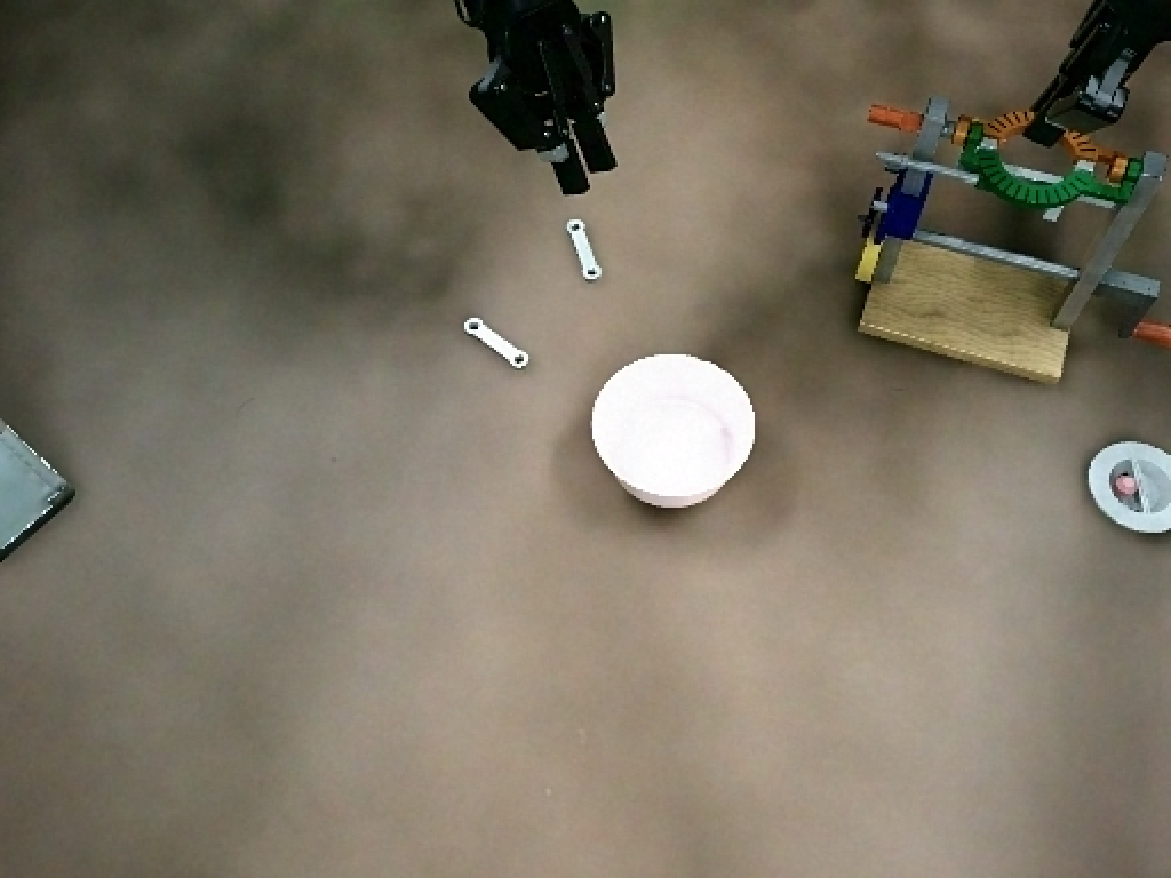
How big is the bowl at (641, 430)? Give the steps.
True size ≈ 11.7 cm
Edge pixels: (618, 372), (727, 481)
Apparent size = √((727 - 618)² + (481 - 372)²) = 154 px
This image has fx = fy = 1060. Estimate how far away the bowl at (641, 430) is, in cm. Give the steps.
Depth = focal length × true size / apparent size = 1060 × 11.7 / 154 = 80.5 cm
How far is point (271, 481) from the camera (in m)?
0.829
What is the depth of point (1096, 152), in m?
0.725
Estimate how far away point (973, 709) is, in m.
0.723
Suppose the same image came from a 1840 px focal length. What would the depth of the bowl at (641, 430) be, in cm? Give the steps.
Depth = focal length × true size / apparent size = 1840 × 11.7 / 154 = 139.8 cm
